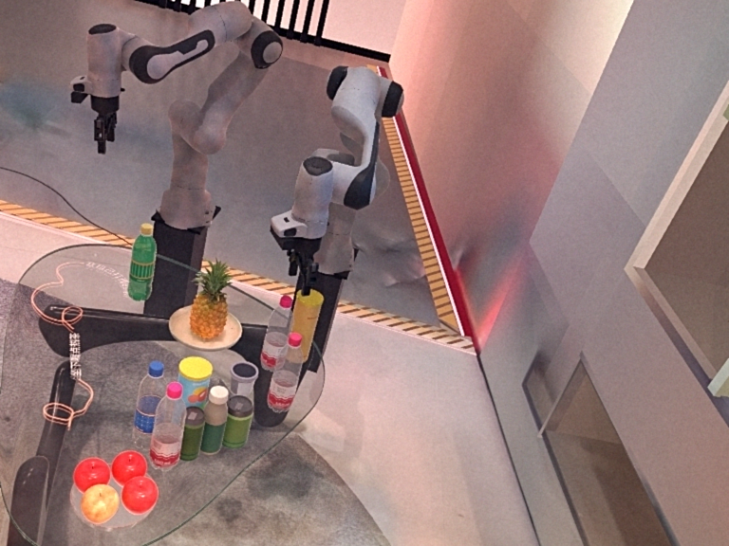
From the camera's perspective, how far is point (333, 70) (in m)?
2.182

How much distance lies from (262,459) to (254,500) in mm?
163

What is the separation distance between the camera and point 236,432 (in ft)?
5.918

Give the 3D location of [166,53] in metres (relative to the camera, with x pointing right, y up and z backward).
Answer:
(-0.523, 0.581, -2.113)

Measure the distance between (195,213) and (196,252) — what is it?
6.21 inches

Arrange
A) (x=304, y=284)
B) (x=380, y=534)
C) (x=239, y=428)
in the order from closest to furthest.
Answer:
(x=239, y=428) → (x=304, y=284) → (x=380, y=534)

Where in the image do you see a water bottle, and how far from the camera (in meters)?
(284, 363), 1.891 meters

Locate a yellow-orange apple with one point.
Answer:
[95, 509]

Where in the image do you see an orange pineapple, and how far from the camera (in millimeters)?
(214,305), 2095 millimeters

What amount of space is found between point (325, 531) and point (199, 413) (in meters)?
0.665

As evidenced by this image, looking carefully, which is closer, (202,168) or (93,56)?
(93,56)

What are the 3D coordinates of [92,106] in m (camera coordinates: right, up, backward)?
(-0.738, 0.452, -2.169)

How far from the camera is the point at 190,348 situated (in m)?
2.092

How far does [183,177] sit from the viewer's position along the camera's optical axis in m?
2.521

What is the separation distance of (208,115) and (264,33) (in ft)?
0.971

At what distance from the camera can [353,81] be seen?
80.68 inches

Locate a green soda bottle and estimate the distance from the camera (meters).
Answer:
[142, 255], 2.135 meters

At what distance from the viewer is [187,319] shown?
7.212ft

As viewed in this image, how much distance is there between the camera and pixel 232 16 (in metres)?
2.266

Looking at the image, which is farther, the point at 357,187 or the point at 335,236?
the point at 335,236

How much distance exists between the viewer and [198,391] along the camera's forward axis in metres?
1.739
